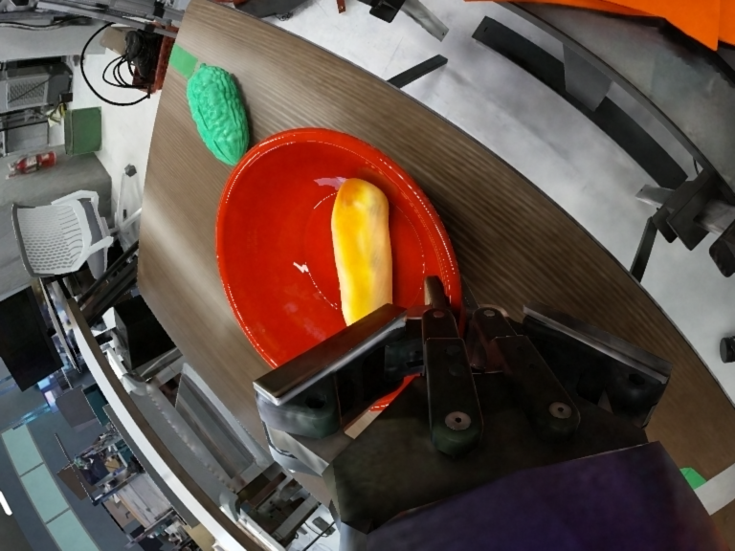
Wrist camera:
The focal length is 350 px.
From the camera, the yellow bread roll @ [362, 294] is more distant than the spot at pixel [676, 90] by 10.1 cm.
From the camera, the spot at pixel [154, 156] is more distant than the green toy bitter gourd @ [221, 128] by 12.1 cm.
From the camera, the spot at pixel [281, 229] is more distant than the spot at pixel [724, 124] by 14.5 cm.
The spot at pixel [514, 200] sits 17.8 cm from the camera.
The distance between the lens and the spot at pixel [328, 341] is 10.5 cm.
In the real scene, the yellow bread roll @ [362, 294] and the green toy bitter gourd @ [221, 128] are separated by 16.4 cm, point to point.
